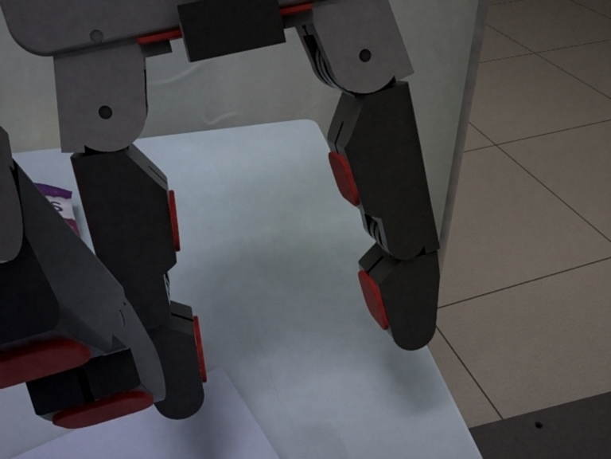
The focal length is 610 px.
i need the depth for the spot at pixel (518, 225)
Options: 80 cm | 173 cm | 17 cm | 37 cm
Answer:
173 cm
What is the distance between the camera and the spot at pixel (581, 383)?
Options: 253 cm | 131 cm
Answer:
131 cm
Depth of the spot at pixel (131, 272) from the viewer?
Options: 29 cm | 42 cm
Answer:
29 cm
